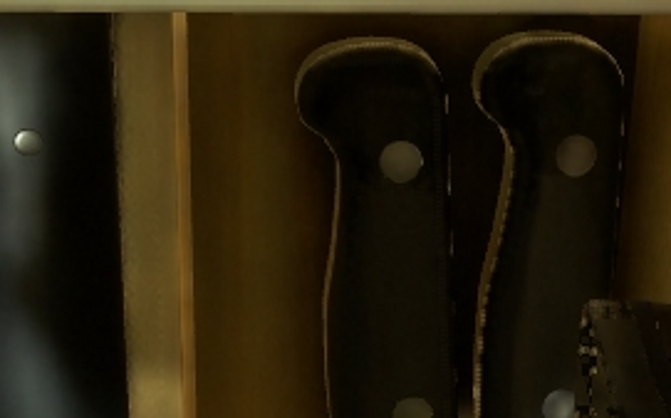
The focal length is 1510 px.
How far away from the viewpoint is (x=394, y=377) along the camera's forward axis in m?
0.222

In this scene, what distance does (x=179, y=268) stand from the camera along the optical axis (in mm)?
183

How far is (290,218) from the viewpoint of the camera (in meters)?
0.227

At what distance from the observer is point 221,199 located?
0.225 m

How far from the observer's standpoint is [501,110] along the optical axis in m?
0.212

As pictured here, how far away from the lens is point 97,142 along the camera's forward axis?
217 mm

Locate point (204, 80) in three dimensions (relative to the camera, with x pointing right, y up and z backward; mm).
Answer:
(-19, 18, -219)

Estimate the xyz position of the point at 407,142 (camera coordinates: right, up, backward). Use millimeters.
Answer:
(10, 9, -212)

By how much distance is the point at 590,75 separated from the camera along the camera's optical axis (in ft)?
0.692

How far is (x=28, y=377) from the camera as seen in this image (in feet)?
0.735
